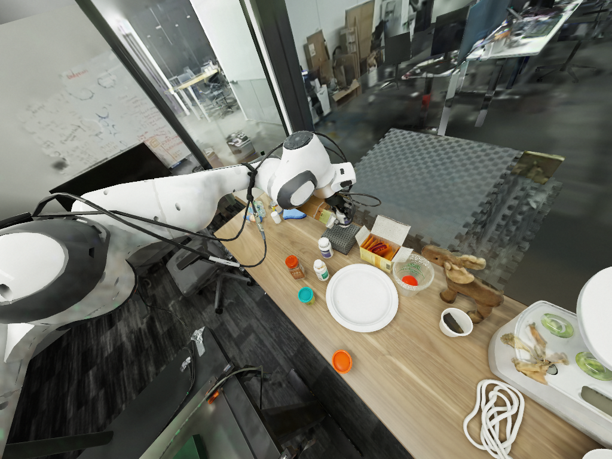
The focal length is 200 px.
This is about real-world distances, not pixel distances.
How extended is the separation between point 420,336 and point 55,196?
0.750 meters

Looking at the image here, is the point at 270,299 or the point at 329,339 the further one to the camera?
the point at 270,299

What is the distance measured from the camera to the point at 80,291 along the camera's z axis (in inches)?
8.61

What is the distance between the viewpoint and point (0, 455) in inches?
8.39

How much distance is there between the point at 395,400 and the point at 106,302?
0.611 meters

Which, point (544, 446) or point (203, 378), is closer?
point (544, 446)

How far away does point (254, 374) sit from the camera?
24.33 inches

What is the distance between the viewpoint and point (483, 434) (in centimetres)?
38.9

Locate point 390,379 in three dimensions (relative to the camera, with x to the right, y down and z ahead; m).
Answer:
(0.213, 0.378, 0.491)

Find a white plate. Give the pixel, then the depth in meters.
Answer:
[364,303], 0.617 meters

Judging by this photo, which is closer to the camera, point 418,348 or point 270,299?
point 418,348

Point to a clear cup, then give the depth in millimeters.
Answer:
[409,262], 563 millimeters

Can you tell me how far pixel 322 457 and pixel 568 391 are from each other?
1.418 m

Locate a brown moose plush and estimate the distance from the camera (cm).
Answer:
[455, 278], 46.3 cm

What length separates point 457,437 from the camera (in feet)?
1.334

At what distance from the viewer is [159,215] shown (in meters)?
0.309

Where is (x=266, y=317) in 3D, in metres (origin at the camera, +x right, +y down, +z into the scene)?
(-0.364, 0.806, 1.785)

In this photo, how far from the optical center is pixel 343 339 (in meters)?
0.573

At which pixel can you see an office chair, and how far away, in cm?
(184,275), 166.5 cm

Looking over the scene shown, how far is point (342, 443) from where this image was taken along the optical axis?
1129mm

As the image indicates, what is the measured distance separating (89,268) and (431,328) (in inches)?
27.75

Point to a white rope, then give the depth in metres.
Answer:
[484,447], 0.387 metres
